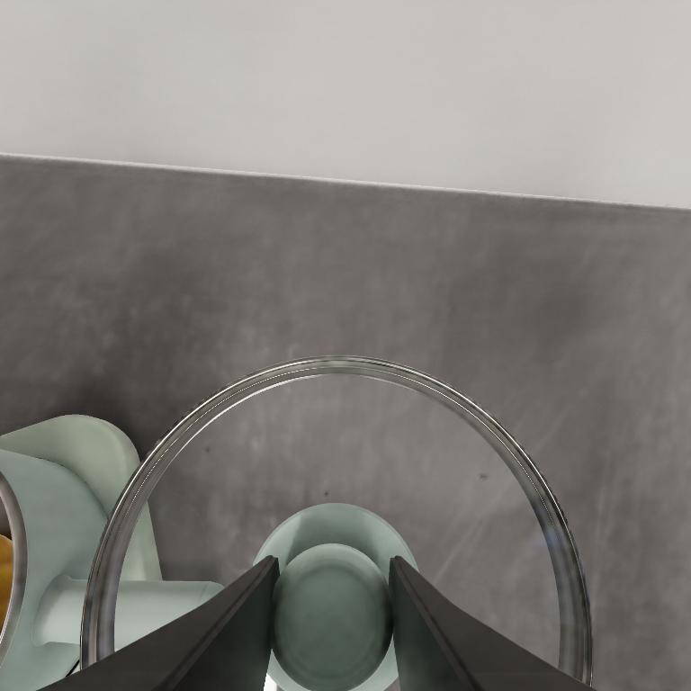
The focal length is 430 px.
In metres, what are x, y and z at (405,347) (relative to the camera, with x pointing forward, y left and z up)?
(0.385, -0.053, -0.002)

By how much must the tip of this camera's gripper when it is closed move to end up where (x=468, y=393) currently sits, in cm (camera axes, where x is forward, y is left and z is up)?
(25.9, -10.9, 1.6)

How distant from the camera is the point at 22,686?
8.11 inches

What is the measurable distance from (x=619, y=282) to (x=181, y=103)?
44.0 cm

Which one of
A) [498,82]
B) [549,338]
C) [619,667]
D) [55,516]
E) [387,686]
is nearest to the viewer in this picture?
[387,686]

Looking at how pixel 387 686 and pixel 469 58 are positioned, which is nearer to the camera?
pixel 387 686

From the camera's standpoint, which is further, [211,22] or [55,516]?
[211,22]

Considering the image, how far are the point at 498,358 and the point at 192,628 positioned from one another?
0.356 meters

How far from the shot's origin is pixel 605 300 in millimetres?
403

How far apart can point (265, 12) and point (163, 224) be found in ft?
0.697

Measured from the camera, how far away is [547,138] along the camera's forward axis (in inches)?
15.23

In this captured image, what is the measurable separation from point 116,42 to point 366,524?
0.411m

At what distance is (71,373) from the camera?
0.376 meters

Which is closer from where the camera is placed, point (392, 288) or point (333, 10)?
point (333, 10)

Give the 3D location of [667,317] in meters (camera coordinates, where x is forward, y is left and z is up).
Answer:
(0.396, -0.296, 0.026)

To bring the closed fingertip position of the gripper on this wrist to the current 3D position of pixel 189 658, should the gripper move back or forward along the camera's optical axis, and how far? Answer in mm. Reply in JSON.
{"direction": "back", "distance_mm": 56}

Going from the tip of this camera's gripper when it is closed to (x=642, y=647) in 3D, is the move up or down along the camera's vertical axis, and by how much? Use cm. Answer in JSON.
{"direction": "down", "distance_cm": 15.4}

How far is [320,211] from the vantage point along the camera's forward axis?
0.440 metres

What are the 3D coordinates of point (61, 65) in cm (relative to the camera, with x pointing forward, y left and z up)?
(36.6, 24.1, 23.8)

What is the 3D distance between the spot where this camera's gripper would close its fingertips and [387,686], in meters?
0.037

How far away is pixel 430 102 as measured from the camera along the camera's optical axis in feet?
1.198

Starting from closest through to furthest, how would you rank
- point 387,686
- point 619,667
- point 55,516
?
point 387,686
point 55,516
point 619,667

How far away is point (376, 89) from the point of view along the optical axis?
14.14 inches

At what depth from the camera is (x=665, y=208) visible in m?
0.442

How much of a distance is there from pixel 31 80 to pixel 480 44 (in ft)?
1.263

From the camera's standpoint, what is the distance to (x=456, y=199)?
0.446 m

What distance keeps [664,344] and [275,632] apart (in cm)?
42.4
